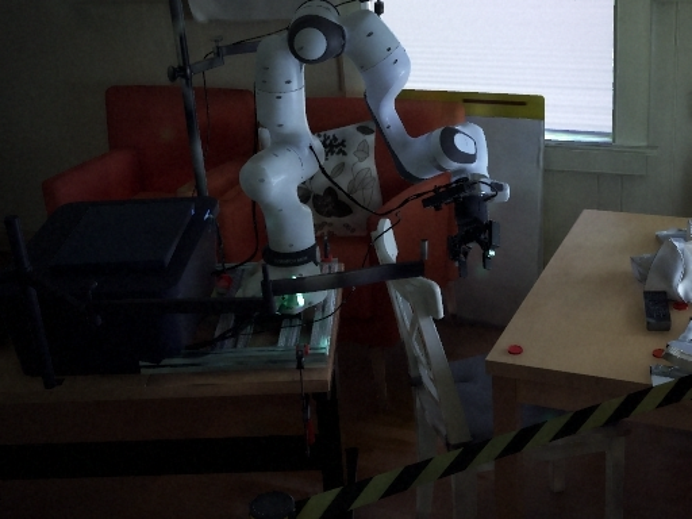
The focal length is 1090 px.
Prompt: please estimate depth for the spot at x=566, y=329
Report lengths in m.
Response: 2.46 metres

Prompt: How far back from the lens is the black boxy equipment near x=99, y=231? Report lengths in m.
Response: 2.62 metres

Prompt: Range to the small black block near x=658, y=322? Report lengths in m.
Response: 2.40 metres

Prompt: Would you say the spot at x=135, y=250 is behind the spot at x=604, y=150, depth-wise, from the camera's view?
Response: no

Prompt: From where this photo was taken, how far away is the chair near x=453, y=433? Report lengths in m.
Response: 2.54 metres

